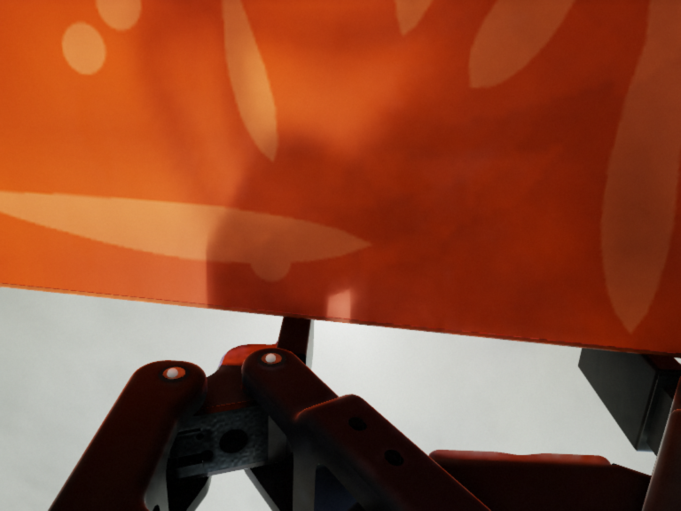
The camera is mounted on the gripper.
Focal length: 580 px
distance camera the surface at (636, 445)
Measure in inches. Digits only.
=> 5.2
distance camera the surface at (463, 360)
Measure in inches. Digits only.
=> 9.8
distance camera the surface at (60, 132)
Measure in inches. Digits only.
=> 5.1
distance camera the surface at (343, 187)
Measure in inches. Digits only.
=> 4.9
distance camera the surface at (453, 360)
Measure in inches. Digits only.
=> 9.8
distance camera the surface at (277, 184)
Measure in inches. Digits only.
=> 5.0
